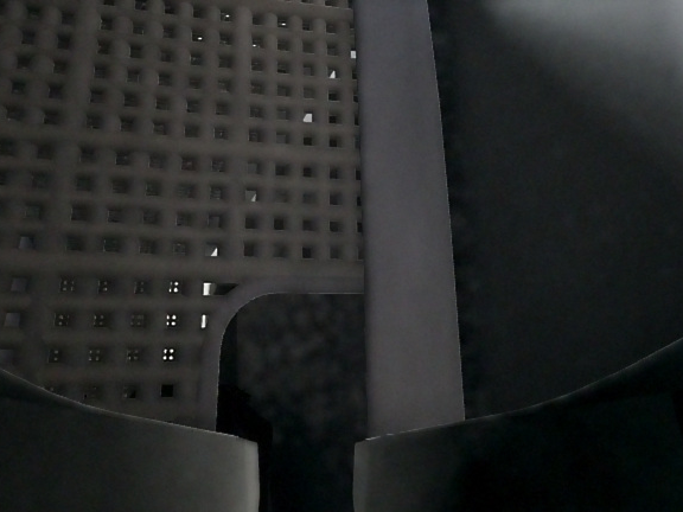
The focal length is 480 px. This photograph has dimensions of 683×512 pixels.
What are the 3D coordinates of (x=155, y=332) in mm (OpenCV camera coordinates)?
(-28, 11, 70)

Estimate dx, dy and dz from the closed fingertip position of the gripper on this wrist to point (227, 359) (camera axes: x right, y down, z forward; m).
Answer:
(-0.066, 0.029, 0.213)

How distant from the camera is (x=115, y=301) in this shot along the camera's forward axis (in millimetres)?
69

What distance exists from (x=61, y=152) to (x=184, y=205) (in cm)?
2.1

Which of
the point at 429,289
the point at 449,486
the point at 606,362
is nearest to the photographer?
the point at 449,486

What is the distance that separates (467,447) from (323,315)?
0.128 m

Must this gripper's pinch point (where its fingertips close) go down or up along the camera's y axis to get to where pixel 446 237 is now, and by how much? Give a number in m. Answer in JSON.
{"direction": "up", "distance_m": 0.039}

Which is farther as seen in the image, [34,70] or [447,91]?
[447,91]

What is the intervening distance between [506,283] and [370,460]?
0.039 meters

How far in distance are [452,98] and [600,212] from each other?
4.5 centimetres

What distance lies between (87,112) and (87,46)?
0.041ft

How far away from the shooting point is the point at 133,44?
0.083 meters

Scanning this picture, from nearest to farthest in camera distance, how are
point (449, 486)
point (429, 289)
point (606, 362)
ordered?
point (449, 486)
point (606, 362)
point (429, 289)

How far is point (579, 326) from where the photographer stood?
7.0cm

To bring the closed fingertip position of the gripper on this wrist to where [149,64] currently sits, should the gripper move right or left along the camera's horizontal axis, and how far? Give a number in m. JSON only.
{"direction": "left", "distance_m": 0.028}

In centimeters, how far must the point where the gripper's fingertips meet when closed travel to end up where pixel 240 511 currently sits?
2.3

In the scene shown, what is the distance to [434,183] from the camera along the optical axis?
0.308ft

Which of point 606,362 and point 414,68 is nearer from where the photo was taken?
point 606,362

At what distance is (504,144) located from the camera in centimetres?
8.7

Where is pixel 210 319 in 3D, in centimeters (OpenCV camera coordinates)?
(-2.0, 1.0, 7.3)

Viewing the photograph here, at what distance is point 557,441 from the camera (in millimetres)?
20

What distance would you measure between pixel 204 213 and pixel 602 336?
0.061 metres

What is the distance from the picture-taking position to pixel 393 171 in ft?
0.299

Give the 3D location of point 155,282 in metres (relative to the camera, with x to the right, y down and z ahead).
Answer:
(-0.029, 0.004, 0.072)

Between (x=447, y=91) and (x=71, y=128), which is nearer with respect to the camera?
(x=71, y=128)

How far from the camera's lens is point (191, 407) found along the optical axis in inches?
2.72

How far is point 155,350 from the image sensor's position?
70 mm
